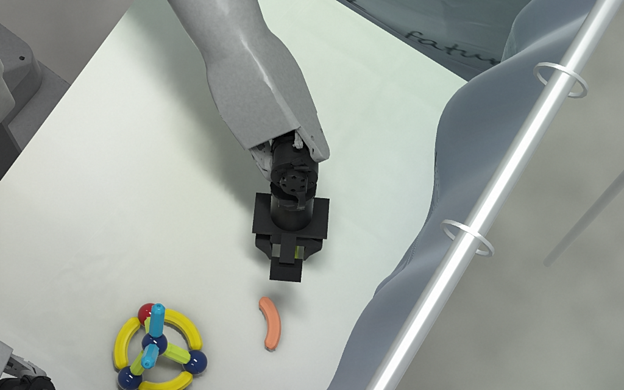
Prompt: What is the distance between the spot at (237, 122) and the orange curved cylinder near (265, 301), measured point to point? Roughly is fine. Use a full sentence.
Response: The direct distance between the spot at (237, 122) and the orange curved cylinder near (265, 301) works out to 0.3m.

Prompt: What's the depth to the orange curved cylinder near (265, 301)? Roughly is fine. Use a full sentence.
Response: Seen from the camera, the orange curved cylinder near (265, 301) lies at a depth of 1.9m.

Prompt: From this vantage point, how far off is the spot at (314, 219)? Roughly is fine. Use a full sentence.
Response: From the lens, the spot at (314, 219) is about 1.9m away.

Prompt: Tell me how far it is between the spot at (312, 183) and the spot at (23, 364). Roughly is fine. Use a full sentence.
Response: distance from the spot at (312, 183) to the spot at (23, 364) is roughly 0.4m

